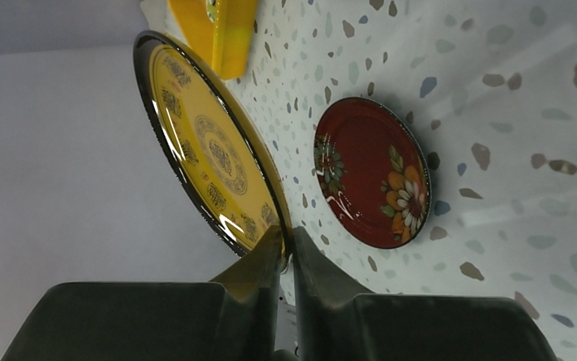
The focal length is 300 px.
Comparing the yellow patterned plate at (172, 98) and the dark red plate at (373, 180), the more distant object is the dark red plate.
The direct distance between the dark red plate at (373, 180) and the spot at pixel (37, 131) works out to 70.3 centimeters.
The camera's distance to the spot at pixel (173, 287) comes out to 3.5 centimeters.
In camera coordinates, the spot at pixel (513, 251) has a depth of 21.5 centimeters.
